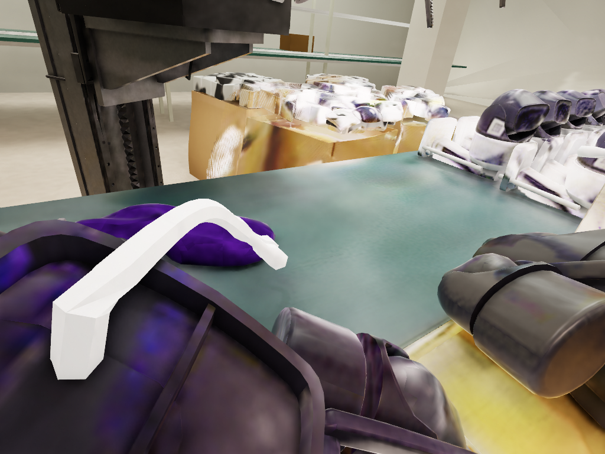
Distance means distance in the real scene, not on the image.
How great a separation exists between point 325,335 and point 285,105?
1.593m

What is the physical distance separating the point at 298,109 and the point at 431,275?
1.365 metres

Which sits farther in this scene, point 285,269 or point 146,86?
point 146,86

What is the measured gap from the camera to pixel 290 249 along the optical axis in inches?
14.27

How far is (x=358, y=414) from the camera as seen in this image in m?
0.126

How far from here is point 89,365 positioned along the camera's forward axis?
0.141 feet

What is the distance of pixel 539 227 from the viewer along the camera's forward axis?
1.531 ft

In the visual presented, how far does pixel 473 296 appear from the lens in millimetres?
201

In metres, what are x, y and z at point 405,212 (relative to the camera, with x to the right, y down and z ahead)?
(0.147, -0.021, 0.469)

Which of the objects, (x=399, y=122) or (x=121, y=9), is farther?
(x=399, y=122)

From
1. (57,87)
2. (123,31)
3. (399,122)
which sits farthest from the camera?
(399,122)

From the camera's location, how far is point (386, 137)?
1.623 m

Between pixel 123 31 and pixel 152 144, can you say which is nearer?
pixel 123 31

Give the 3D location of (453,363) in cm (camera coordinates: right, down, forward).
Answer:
(11.2, 10.2, 24.4)

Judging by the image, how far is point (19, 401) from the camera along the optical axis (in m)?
0.040

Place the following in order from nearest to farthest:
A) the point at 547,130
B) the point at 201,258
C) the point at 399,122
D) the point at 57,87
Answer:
1. the point at 201,258
2. the point at 57,87
3. the point at 547,130
4. the point at 399,122

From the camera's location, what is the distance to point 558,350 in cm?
15.9

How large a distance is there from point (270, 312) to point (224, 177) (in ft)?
0.981

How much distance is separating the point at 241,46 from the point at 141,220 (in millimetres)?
348

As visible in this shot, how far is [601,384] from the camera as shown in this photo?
195mm

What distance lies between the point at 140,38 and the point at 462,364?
54.2cm

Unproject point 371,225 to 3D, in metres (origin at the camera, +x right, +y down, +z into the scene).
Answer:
(0.090, -0.002, 0.427)

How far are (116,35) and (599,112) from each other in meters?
0.927
